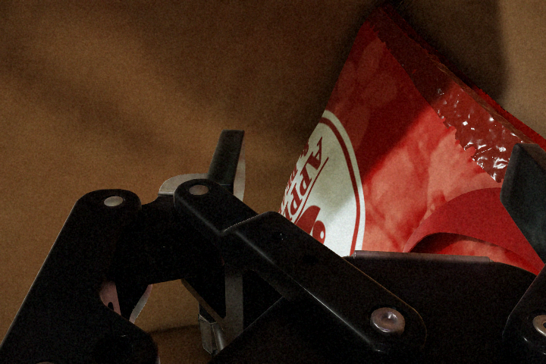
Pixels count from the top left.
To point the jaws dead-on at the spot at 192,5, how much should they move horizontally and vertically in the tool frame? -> left 81 mm / up 27 mm
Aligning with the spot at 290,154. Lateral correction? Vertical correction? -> left 32 mm / down 106 mm
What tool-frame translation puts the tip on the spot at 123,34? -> left 117 mm / up 15 mm / forward 104 mm
